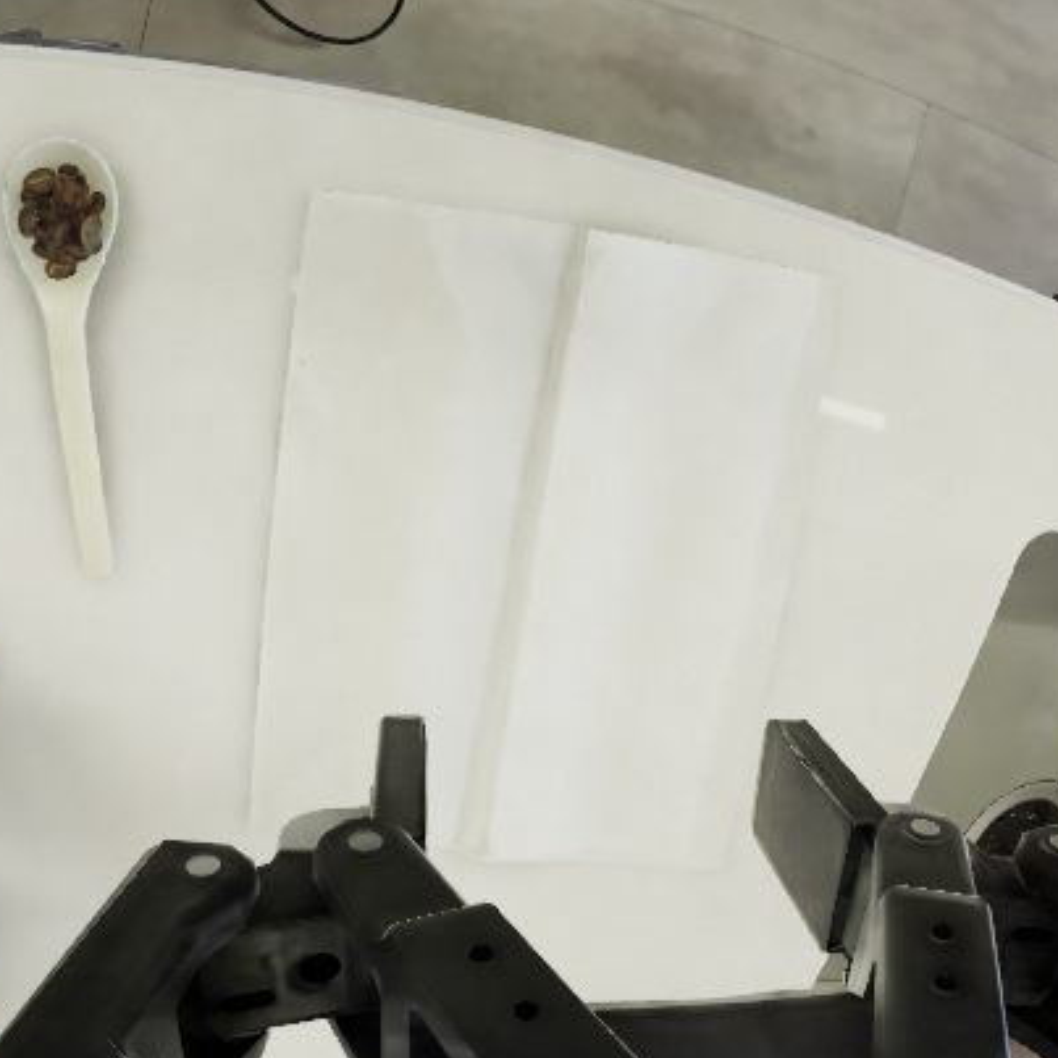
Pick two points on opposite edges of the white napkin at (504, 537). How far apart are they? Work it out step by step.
Real span: about 18.5 cm
Opposite edges: (273, 506), (787, 576)
Span in pixels = sqrt((787 - 273)^2 + (576 - 506)^2) = 519 px
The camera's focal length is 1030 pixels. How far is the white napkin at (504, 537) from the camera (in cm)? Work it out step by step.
Depth = focal length * real span / span in pixels = 1030 * 18.5 / 519 = 36.7 cm
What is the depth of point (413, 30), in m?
1.003
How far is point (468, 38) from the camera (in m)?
1.012
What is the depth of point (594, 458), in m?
0.334
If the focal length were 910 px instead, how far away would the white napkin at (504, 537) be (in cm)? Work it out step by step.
Depth = focal length * real span / span in pixels = 910 * 18.5 / 519 = 32.4 cm
